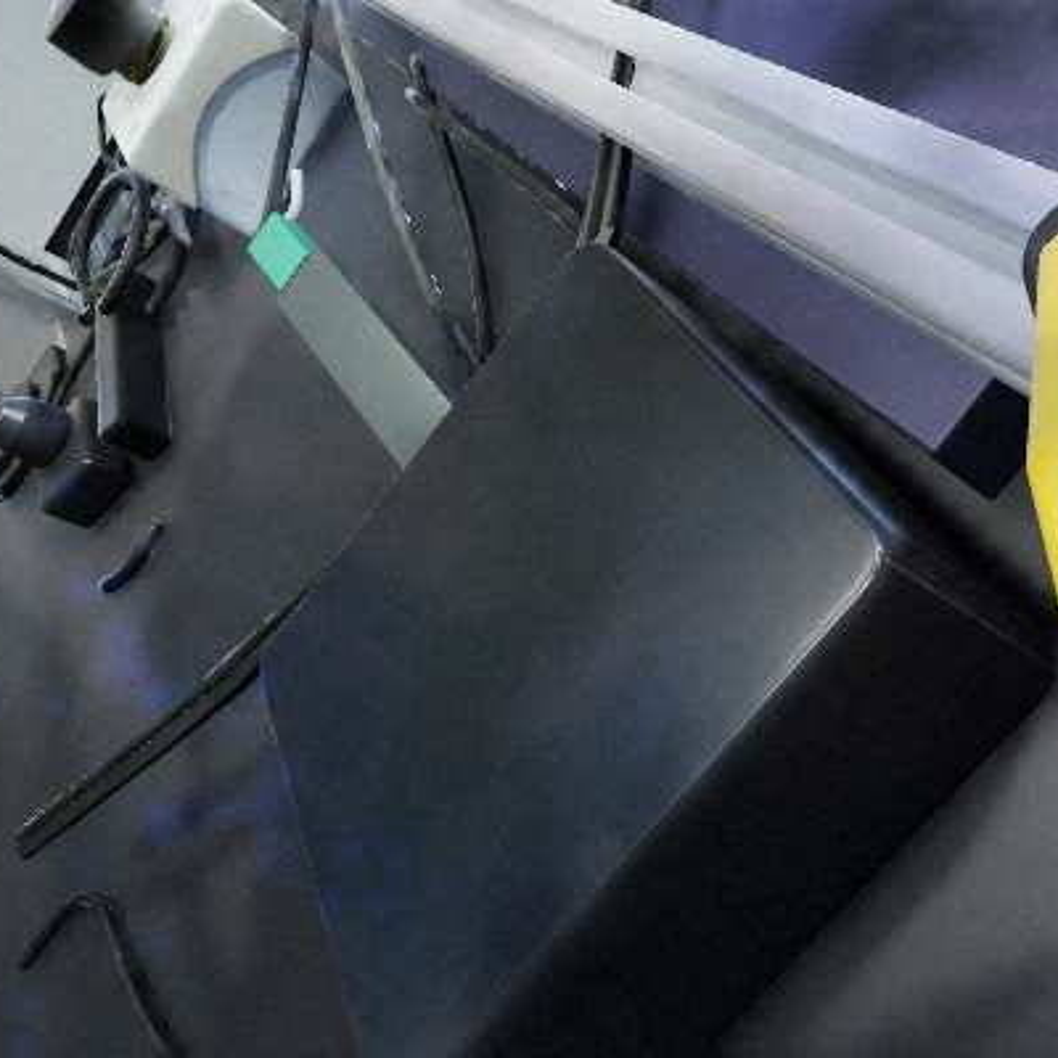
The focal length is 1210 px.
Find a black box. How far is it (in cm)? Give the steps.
Position in the image: (535, 718)
Edge pixels: (337, 967), (843, 439)
Apparent span = sqrt((843 - 337)**2 + (967 - 439)**2) = 731 px
True span ~ 11.8 cm
Depth = focal length * true span / apparent span = 1210 * 11.8 / 731 = 19.5 cm
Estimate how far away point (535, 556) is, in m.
0.21
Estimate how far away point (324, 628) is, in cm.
24.3
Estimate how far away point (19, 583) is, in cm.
53.7
